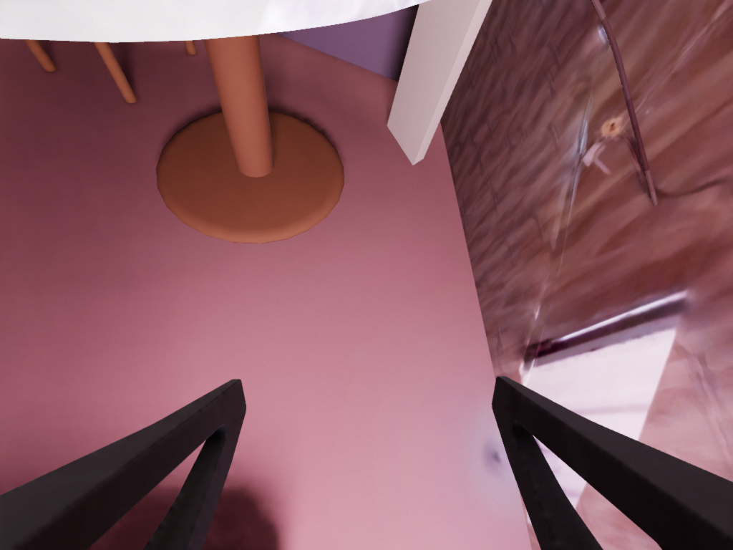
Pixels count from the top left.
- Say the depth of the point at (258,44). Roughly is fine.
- around 69 centimetres
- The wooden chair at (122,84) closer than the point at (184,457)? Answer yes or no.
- no
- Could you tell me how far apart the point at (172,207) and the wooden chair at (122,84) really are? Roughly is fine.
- around 53 centimetres
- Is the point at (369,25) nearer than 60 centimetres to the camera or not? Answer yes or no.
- no
